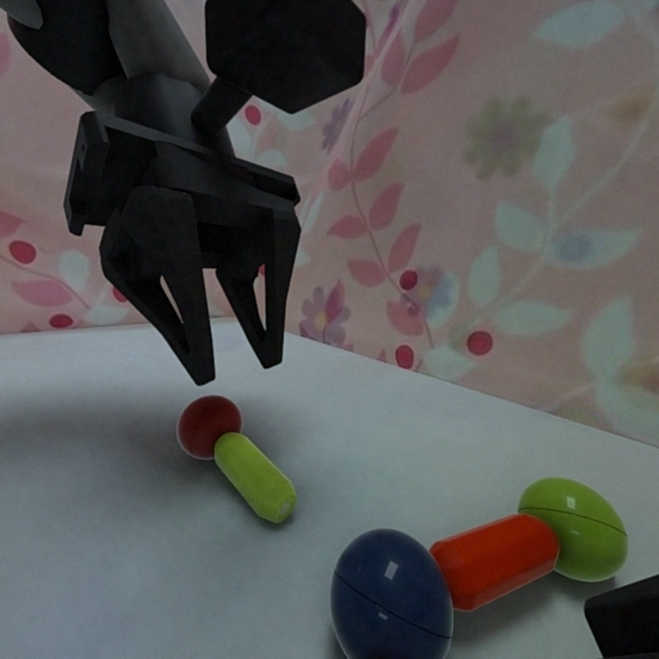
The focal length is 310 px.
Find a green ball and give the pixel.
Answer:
(583, 519)

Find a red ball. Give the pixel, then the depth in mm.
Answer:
[208, 418], 161 mm

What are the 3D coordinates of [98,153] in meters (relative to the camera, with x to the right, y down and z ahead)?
(-0.084, -0.064, 0.112)

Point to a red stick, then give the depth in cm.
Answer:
(518, 542), 10.3 cm

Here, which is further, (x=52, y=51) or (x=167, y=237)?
(x=52, y=51)

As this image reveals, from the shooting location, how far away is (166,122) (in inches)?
5.58

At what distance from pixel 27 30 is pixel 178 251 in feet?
0.458

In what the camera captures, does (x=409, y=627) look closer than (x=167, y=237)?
Yes

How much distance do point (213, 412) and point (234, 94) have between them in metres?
0.147

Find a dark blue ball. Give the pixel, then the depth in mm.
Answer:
(407,597), 78 mm

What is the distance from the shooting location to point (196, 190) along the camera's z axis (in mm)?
129

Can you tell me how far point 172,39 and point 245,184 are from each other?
0.073m

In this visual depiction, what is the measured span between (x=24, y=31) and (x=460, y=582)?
0.946 ft

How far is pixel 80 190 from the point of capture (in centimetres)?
13.5

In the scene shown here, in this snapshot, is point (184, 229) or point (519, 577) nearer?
point (519, 577)

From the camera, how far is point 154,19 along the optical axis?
142 millimetres

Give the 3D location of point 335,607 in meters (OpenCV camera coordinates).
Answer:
(0.002, 0.075, 0.084)

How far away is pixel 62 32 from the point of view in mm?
143

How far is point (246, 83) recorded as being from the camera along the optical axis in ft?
0.376

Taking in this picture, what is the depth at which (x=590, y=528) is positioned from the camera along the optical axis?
0.356ft

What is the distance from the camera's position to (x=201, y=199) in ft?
0.435

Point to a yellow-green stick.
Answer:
[243,459]
